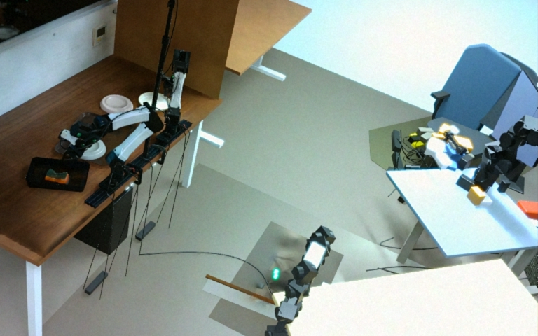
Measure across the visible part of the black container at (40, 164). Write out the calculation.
Actual size ~ 26.7 cm
Edge pixels: (28, 171), (87, 177)
Size in pixels = sqrt((87 - 28)**2 + (177 - 171)**2) = 59 px
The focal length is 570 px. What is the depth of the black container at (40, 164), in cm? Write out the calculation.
Depth = focal length * actual size / size in pixels = 570 * 26.7 / 59 = 257.9 cm
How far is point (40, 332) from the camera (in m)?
2.757
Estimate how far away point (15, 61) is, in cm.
289.8
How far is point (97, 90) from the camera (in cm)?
335.7
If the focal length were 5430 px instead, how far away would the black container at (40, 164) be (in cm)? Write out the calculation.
Depth = focal length * actual size / size in pixels = 5430 * 26.7 / 59 = 2457.3 cm
